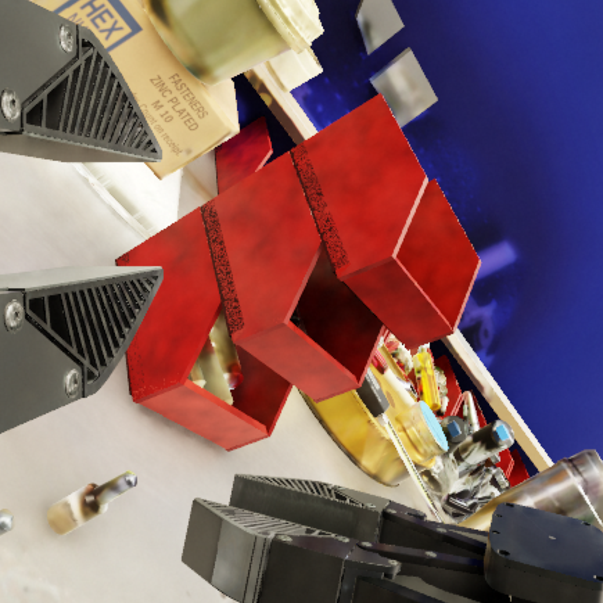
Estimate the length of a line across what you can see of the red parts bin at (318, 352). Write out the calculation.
Real size ≈ 15.9 cm
Edge pixels: (228, 188), (341, 393)
Size in the image = √((341 - 228)² + (393 - 188)²) = 234 px
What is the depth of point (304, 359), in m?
0.461
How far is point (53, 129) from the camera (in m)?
0.144
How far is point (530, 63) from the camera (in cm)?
92.8
